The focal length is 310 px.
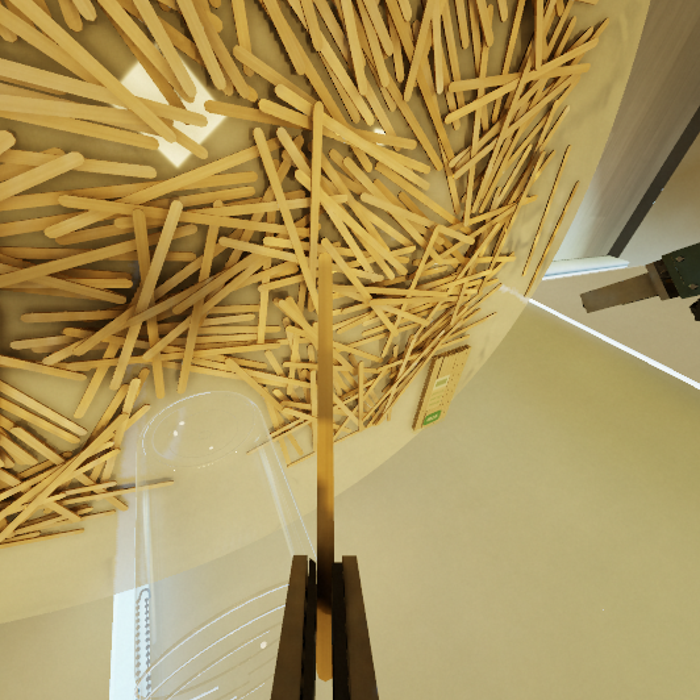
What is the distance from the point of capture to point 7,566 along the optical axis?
0.253 m

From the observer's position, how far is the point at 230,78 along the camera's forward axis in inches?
5.28

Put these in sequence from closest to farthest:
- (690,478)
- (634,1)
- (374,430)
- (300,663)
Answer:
1. (300,663)
2. (634,1)
3. (374,430)
4. (690,478)

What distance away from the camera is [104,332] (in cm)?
17.3

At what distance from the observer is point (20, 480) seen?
206 mm

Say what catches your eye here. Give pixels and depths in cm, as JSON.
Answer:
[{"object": "clear jar", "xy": [211, 486], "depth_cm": 18.7}, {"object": "wooden stick", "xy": [40, 76], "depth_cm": 10.5}]

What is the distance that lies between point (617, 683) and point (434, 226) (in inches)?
21.76

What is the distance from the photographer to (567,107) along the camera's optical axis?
26.1 centimetres

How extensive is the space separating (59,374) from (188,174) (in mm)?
146

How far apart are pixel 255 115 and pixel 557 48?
0.232m

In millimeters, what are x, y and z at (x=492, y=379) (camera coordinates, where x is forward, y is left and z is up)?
(843, -357, -65)

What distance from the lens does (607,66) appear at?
25.9cm

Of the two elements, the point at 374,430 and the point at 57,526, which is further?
the point at 374,430

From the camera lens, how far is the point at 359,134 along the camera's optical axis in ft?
0.605

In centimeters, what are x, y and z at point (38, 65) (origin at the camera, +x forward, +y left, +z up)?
(10.6, 12.8, 11.7)

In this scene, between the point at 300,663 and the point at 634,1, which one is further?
the point at 634,1

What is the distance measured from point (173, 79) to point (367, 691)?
8.62 inches

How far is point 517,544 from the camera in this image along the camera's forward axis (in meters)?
0.520
